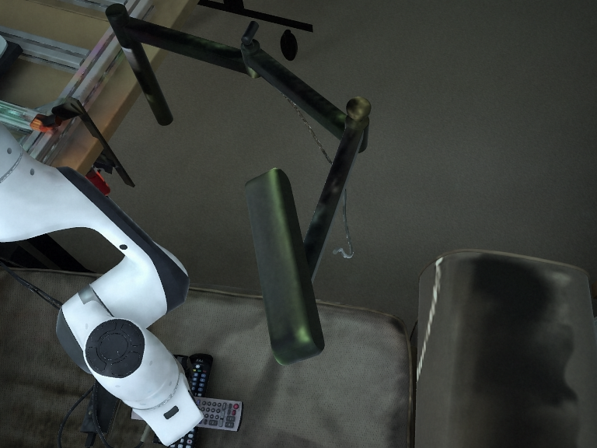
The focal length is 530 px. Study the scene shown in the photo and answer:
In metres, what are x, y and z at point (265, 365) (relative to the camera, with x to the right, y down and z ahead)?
(-0.062, 0.267, 1.000)

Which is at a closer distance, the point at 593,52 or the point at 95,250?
the point at 95,250

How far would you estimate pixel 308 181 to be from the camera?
1.751m

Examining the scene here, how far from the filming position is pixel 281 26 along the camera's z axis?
2080mm

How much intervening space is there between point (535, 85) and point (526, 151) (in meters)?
0.286

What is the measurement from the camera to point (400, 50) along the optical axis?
78.11 inches

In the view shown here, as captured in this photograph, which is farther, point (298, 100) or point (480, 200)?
point (480, 200)

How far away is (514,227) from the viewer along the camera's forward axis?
163.0cm

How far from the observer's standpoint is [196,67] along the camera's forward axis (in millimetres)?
2011

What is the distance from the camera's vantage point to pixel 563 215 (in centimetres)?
163.9

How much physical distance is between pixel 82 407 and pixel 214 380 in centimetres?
25.3

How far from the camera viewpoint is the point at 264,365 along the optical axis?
1001mm

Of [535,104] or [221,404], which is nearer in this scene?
[221,404]

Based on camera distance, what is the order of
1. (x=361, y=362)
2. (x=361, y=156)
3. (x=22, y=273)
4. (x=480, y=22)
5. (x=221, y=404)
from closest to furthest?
(x=221, y=404) → (x=361, y=362) → (x=22, y=273) → (x=361, y=156) → (x=480, y=22)

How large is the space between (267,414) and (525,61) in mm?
1601

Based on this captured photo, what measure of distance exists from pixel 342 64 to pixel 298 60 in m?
0.167

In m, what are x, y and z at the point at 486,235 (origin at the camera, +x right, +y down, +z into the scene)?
(0.574, 0.034, 1.624)

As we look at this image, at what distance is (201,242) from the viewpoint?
1.675 metres

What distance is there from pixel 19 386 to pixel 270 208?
812mm

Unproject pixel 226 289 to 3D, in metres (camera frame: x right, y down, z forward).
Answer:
(-0.149, 0.136, 1.104)

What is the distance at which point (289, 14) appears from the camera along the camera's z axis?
2108mm

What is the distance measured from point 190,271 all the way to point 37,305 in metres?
0.570

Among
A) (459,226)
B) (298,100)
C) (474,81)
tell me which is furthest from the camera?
(474,81)
